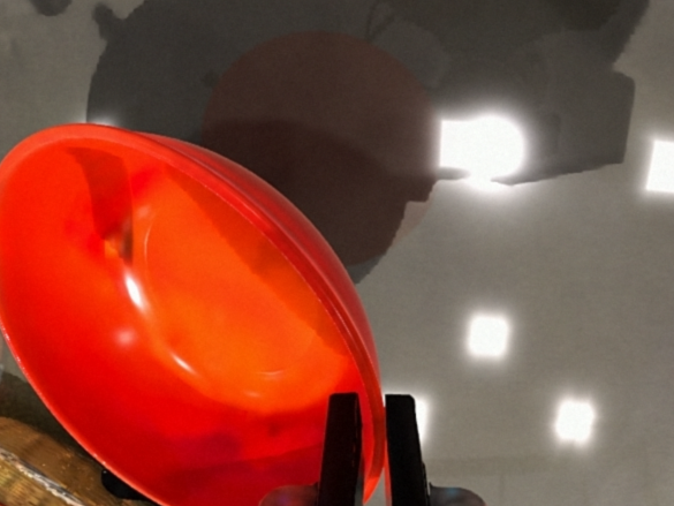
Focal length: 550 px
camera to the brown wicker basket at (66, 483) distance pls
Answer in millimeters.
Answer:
The camera is 300 millimeters from the brown wicker basket at (66, 483).
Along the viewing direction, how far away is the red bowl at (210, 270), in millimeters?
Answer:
It's roughly 181 millimeters from the lens.
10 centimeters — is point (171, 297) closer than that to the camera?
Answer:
Nope.
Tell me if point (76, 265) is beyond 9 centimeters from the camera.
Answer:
Yep.
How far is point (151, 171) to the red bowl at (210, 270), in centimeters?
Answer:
That's roughly 3.9 centimeters.
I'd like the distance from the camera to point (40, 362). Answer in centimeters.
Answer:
Estimated at 17.8 centimeters.
